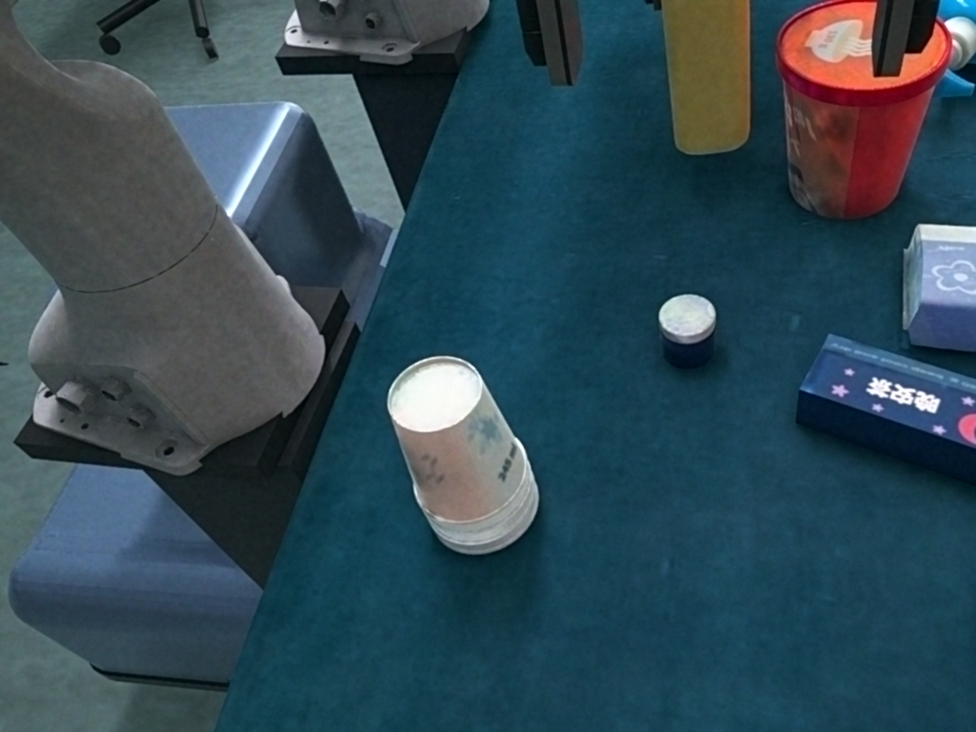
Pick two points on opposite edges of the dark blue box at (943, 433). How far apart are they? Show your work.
True span ≈ 6.1 cm
Opposite edges: (931, 470), (963, 375)
Apparent span = sqrt((963 - 931)^2 + (470 - 375)^2) = 100 px
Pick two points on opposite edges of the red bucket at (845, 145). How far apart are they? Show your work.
True span ≈ 9.0 cm
Opposite edges: (787, 147), (911, 153)
Apparent span = sqrt((911 - 787)^2 + (153 - 147)^2) = 124 px
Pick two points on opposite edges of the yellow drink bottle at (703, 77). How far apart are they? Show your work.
True span ≈ 5.9 cm
Opposite edges: (669, 77), (749, 77)
Apparent span = 749 - 669 = 80 px
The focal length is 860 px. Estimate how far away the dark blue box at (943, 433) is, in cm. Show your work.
Distance = focal length * true span / apparent span = 860 * 6.1 / 100 = 52.5 cm
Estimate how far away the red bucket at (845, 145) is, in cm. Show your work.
Distance = focal length * true span / apparent span = 860 * 9.0 / 124 = 62.4 cm
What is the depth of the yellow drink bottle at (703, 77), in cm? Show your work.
Distance = focal length * true span / apparent span = 860 * 5.9 / 80 = 63.4 cm
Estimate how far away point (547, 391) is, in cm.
61.8
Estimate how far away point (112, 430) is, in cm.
62.3
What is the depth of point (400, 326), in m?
0.677
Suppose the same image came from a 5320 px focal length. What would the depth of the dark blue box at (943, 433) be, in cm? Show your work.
Distance = focal length * true span / apparent span = 5320 * 6.1 / 100 = 324.5 cm
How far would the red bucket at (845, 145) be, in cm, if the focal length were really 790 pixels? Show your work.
Distance = focal length * true span / apparent span = 790 * 9.0 / 124 = 57.3 cm
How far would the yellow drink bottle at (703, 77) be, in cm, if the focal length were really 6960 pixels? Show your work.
Distance = focal length * true span / apparent span = 6960 * 5.9 / 80 = 513.3 cm
